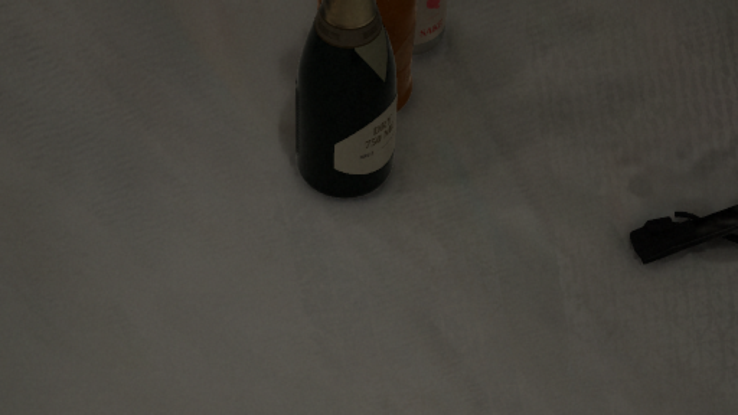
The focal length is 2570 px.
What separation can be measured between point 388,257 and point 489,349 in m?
0.13

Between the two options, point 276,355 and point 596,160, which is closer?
point 276,355

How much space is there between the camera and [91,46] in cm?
240.9

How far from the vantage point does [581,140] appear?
2348mm

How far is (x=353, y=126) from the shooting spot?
2.22 m

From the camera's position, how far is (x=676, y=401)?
7.114 feet

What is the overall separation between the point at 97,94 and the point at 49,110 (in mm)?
47

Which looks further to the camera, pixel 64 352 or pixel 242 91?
pixel 242 91

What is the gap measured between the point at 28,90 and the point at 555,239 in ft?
1.67

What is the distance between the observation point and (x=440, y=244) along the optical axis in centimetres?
226.9

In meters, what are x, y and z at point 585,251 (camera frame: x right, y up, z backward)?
(0.191, -0.039, -2.267)

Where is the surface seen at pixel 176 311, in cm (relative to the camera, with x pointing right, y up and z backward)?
(-16.6, -9.0, -221.7)

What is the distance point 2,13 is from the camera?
2.43m

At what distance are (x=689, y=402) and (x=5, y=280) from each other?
23.56 inches

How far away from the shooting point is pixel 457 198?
2.30 m

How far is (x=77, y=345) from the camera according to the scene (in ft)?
7.20

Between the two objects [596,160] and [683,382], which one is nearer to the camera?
[683,382]
